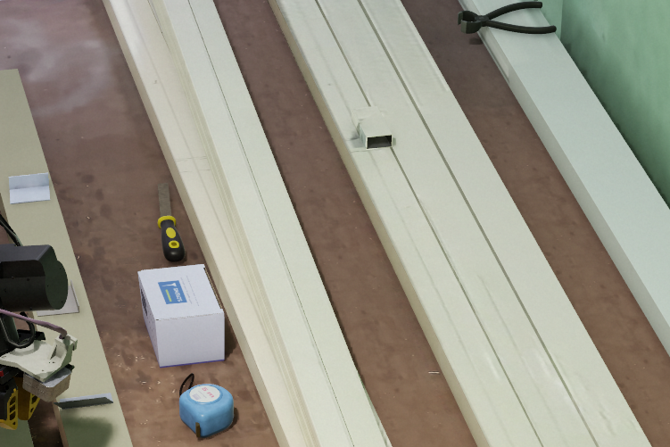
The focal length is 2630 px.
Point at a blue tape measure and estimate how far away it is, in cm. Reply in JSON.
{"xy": [209, 401], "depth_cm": 330.1}
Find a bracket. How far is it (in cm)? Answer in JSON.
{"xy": [79, 401], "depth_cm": 326.8}
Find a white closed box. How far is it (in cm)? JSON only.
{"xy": [186, 312], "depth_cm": 341.1}
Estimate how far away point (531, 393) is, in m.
3.345
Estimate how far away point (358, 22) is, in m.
4.239
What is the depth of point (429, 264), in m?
3.605
